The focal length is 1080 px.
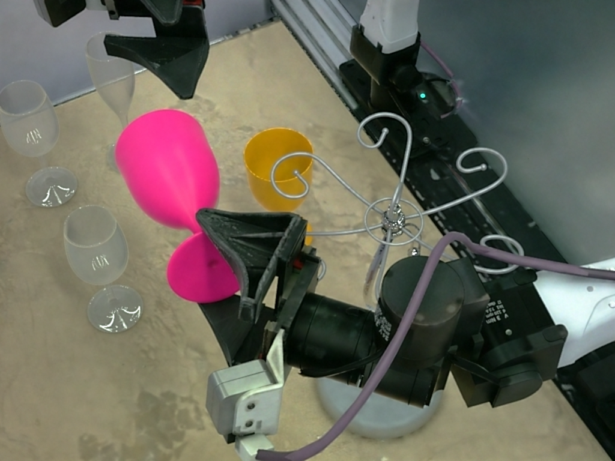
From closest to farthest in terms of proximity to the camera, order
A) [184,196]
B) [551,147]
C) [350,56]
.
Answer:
[184,196] → [551,147] → [350,56]

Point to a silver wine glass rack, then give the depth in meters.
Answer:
[388,223], 1.017 meters

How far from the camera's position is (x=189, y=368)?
130.3cm

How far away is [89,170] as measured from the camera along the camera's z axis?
1485 mm

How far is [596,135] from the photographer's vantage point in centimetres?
149.8

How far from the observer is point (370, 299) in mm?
1079

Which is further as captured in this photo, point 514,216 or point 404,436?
point 514,216

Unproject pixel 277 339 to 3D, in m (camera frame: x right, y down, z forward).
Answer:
(-0.021, 0.075, 0.747)

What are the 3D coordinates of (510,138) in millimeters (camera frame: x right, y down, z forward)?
(281, -127, 1497)

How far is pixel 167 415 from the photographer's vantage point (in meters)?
1.267

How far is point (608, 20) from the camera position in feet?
5.340

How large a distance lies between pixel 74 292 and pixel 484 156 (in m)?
0.577

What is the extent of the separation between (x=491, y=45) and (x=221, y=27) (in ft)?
1.358

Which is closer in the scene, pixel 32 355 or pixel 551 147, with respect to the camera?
pixel 32 355

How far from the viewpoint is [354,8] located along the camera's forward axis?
1.655 metres

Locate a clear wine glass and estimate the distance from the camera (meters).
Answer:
(93, 265), 1.212 meters

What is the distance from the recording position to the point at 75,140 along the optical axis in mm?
1516

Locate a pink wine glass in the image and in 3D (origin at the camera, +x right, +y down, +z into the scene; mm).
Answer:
(167, 153), at (-116, -64, 896)

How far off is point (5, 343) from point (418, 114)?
24.74 inches

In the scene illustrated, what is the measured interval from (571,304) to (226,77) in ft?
2.938
